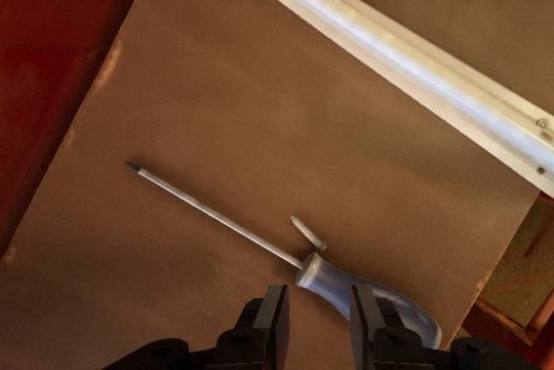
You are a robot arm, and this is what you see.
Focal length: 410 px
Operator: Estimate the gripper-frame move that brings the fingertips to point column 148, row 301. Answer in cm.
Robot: Left by 8.9 centimetres, down by 2.3 centimetres and forward by 6.8 centimetres.
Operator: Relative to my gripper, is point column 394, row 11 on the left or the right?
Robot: Right.
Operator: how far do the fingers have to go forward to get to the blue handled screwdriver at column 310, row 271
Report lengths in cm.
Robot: ~5.9 centimetres.
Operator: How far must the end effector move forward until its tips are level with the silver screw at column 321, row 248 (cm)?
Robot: ~7.2 centimetres.
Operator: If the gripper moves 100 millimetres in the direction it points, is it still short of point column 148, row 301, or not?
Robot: No.
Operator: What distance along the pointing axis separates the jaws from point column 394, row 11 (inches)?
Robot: ~3.2 inches.
